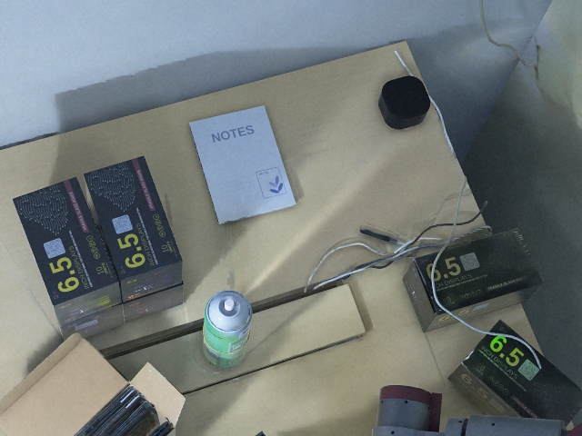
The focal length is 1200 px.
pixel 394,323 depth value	1.89 m.
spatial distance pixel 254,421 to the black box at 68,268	0.38 m.
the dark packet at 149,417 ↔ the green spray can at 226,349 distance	0.15 m.
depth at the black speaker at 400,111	1.98 m.
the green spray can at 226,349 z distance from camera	1.71 m.
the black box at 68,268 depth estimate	1.66 m.
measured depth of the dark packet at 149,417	1.74 m.
